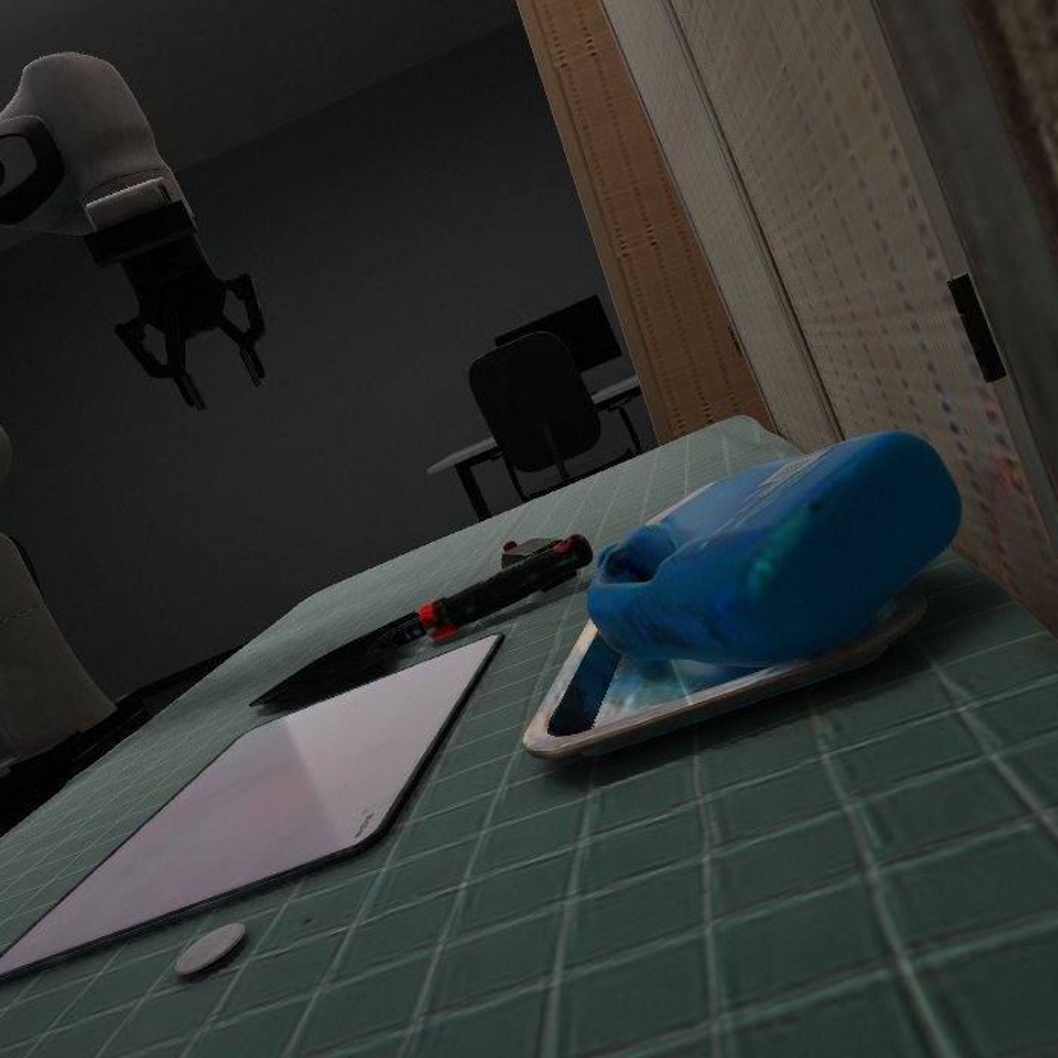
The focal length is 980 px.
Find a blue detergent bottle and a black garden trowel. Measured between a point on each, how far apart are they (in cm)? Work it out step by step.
Blue detergent bottle: at (748, 558), depth ≈ 40.2 cm
Black garden trowel: at (475, 608), depth ≈ 78.7 cm
Difference in the image plane ≈ 17.9 cm
Depth difference = 78.7 - 40.2 = 38.5 cm
Distance = sqrt(difference in the image plane^2 + depth difference^2) = sqrt(17.9^2 + 38.5^2) = 42.5 cm
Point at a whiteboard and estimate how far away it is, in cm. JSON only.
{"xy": [336, 804], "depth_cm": 50.7}
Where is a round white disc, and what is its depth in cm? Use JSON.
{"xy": [212, 955], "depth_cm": 39.2}
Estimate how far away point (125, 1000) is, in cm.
39.7
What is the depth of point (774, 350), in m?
1.06
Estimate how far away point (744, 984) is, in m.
0.25
